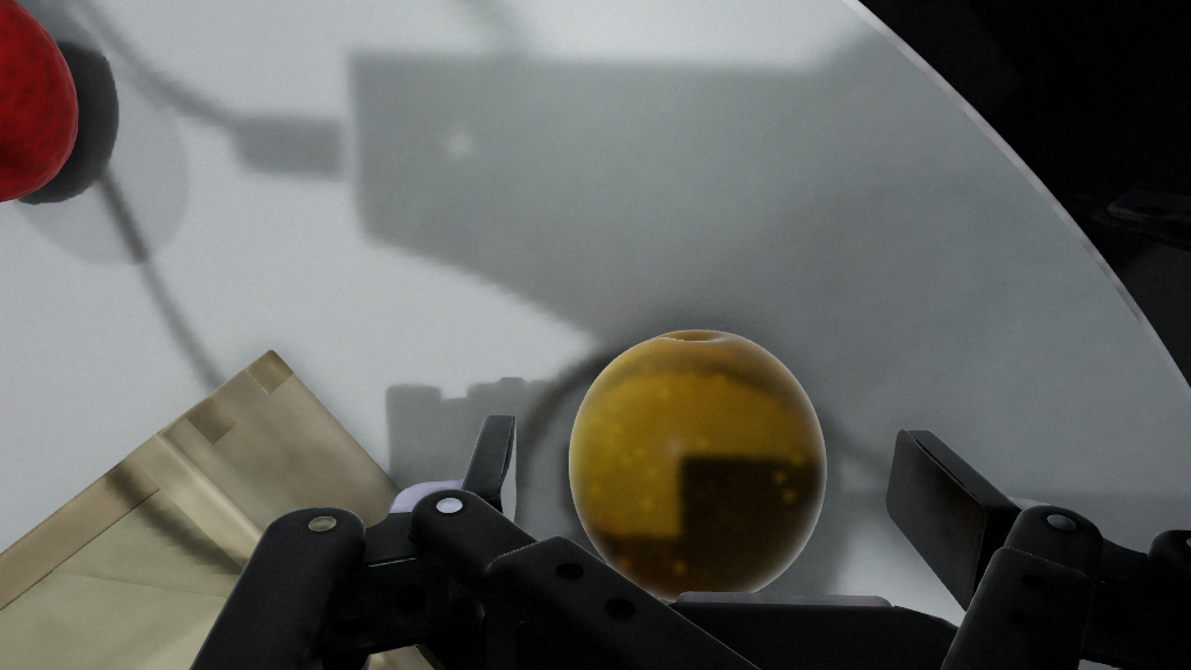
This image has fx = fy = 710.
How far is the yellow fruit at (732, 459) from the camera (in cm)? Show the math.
Real span ≈ 5.4 cm
Endpoints: (570, 479), (825, 448)
Apparent span = sqrt((825 - 570)^2 + (479 - 448)^2) = 257 px
Depth = focal length * real span / apparent span = 710 * 5.4 / 257 = 14.9 cm
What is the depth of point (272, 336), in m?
0.183
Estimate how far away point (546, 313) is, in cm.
18.2
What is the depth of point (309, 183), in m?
0.171
